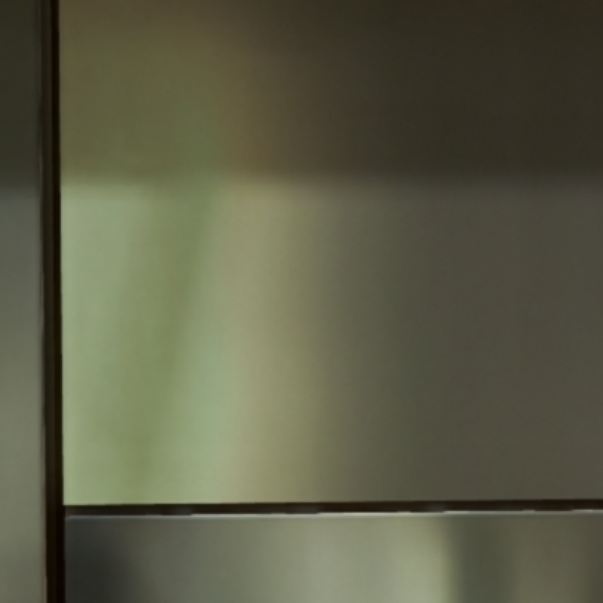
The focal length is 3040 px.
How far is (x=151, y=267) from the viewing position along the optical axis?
1.459 ft

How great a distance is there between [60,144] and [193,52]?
0.103ft

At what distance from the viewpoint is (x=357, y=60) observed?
0.444 m

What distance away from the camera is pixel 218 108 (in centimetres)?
44.3

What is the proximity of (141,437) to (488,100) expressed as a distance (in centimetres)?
7.1

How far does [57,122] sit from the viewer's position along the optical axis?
1.516 feet

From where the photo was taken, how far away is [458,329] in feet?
1.470

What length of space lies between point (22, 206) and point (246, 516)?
56 millimetres

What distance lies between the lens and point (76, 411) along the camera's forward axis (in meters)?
0.445

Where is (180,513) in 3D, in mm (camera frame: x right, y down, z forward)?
(-18, 31, 450)

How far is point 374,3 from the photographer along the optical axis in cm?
44.4

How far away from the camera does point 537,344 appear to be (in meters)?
0.449

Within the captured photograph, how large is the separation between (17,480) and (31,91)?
0.057m

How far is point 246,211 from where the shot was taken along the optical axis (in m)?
0.445

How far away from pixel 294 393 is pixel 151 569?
0.033 meters

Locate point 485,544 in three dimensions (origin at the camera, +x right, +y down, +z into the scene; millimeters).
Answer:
(27, 36, 451)

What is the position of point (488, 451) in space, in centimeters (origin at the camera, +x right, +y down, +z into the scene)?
(2.8, 2.2, 45.0)

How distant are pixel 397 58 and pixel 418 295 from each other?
3.5 centimetres
